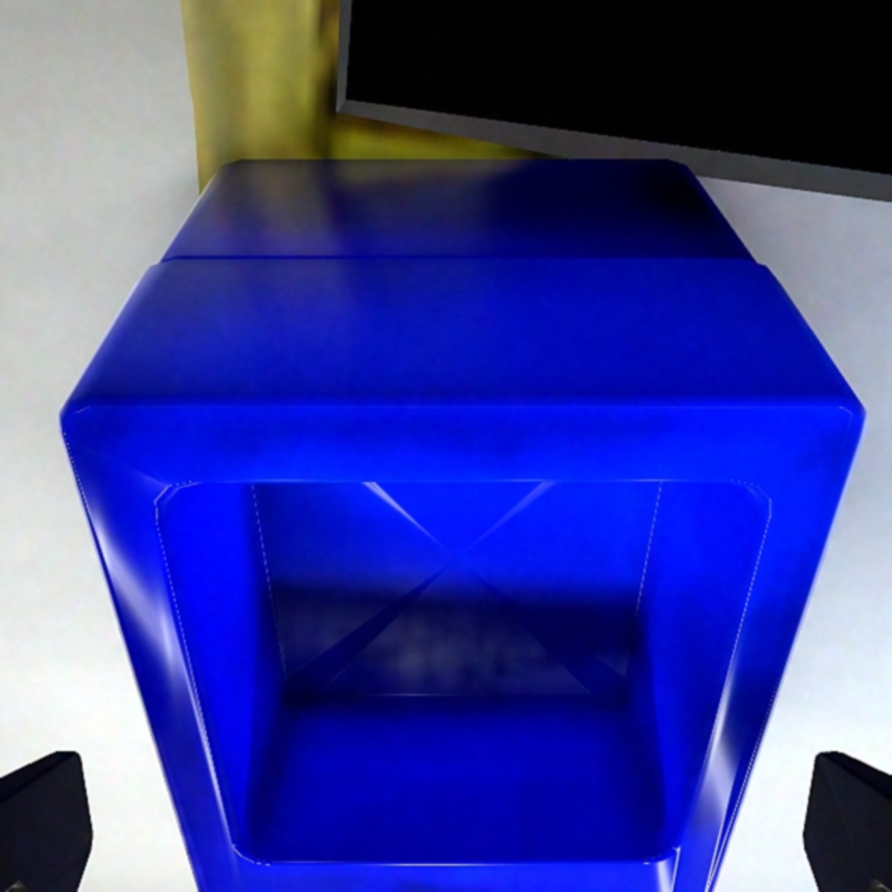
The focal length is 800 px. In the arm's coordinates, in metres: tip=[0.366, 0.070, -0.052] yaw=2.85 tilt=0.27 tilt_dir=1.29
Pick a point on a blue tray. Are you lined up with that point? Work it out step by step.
Blue tray: at (611, 625)
Spot straight below the gripper: (446, 614)
Offset right in the image ≈ 0.027 m
Offset up in the image ≈ -0.002 m
Image right, in the arm's axes = (cos(yaw), sin(yaw)) = (cos(2.85), sin(2.85)) = (-0.958, 0.287)
Image up, in the arm's axes = (-sin(yaw), cos(yaw)) = (-0.287, -0.958)
Move = offset right × image right + offset up × image up = 0.027 × (-0.958, 0.287) + (-0.002) × (-0.287, -0.958) = (-0.025, 0.010) m
New position = tip + move = (0.366, 0.070) + (-0.025, 0.010) = (0.341, 0.080) m
Distance to move = √((-0.025)² + 0.010²) = 0.027 m
Lined up (within 0.02 m)? 0.027 ≥ 0.02, so no
